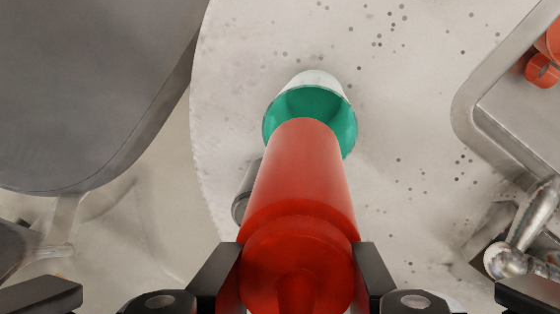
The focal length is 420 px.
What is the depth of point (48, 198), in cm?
94.6
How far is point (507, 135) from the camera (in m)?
0.34
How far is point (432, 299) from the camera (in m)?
0.07
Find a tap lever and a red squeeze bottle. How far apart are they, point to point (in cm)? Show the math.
Tap lever: pixel (541, 196), depth ~ 25.4 cm
Red squeeze bottle: pixel (306, 157), depth ~ 13.9 cm
Gap across the image ~ 14.4 cm
Depth gap = 25.4 - 13.9 = 11.5 cm
Distance = sqrt(gap across the image**2 + depth gap**2) = sqrt(14.4**2 + 11.5**2) = 18.4 cm
